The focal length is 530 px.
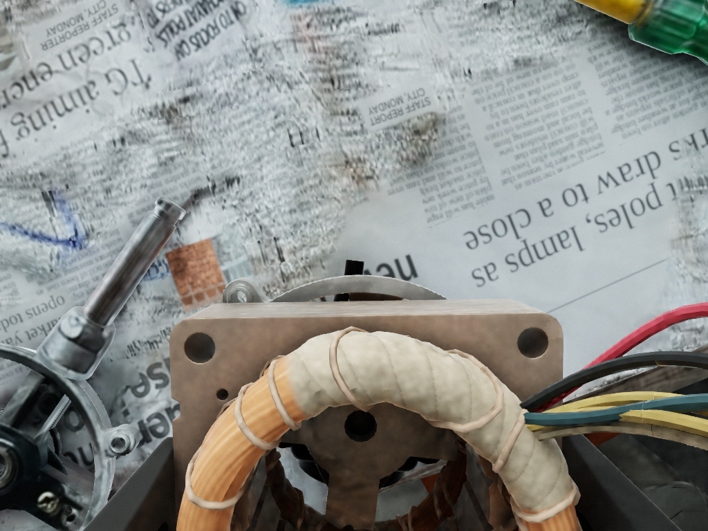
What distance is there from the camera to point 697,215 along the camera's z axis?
18.1 centimetres

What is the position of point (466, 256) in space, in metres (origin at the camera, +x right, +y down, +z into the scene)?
(0.039, -0.003, 0.182)

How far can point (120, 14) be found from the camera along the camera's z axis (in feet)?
0.580

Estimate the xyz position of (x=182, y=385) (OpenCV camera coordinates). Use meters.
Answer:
(-0.032, 0.023, 0.100)

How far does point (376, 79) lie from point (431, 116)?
2.2 centimetres

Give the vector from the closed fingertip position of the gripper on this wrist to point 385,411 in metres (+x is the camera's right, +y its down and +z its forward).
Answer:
(0.005, -0.001, 0.026)

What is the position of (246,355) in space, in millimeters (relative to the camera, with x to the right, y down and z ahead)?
(-20, 17, 99)

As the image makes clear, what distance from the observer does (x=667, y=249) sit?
18.2 centimetres

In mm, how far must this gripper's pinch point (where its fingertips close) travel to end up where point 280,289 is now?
85

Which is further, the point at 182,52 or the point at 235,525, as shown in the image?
the point at 182,52

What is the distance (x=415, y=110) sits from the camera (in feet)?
0.586

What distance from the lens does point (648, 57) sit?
177mm

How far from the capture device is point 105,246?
182 millimetres

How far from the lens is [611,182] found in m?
0.180

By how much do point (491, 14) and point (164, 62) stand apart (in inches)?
4.37

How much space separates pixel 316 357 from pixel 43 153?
150 millimetres

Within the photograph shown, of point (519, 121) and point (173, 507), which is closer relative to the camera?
point (173, 507)

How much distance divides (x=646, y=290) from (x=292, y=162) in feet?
0.427

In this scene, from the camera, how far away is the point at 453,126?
0.587 ft

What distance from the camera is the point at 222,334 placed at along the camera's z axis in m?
0.099

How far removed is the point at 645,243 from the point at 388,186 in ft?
0.298

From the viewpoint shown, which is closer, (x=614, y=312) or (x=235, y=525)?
(x=235, y=525)

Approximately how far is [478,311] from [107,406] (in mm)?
146

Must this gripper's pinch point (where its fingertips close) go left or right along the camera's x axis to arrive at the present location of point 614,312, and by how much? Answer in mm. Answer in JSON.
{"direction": "right", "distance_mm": 88}

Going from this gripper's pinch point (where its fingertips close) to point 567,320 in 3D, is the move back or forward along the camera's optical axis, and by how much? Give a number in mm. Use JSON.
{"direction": "forward", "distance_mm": 75}
